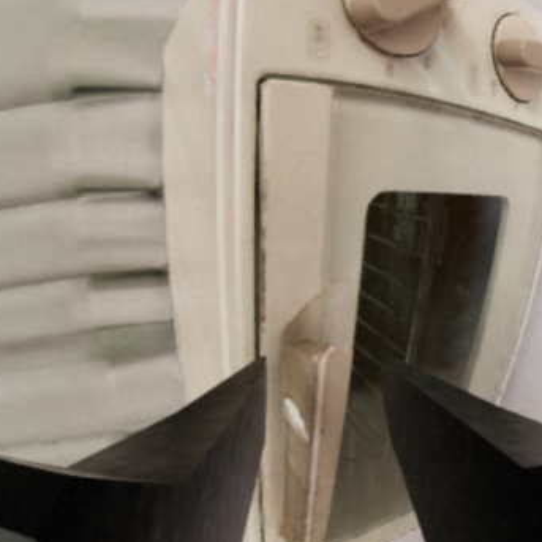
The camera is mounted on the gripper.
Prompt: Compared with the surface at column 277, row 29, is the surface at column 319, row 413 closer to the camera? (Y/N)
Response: N

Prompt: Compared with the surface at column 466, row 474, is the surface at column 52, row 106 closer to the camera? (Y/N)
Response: N

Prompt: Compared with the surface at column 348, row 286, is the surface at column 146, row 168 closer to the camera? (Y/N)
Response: N

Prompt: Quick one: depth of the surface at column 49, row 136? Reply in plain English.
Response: Depth: 0.323 m.

